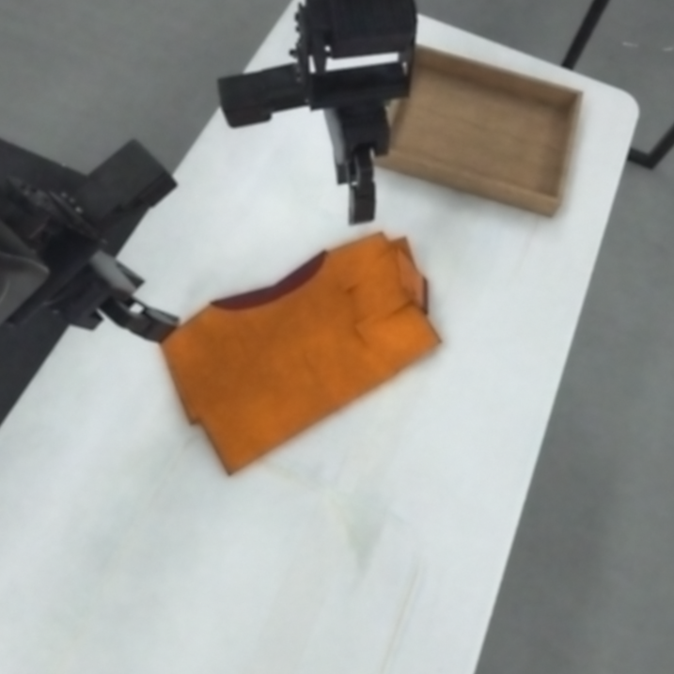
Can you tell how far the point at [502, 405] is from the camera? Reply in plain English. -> It's roughly 72.6cm from the lens.
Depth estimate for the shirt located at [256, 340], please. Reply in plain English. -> About 73.4cm from the camera.
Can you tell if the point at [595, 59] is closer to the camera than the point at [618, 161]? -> no
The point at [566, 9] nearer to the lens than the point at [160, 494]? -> no
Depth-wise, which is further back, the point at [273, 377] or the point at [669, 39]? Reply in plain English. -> The point at [669, 39] sits farther back.
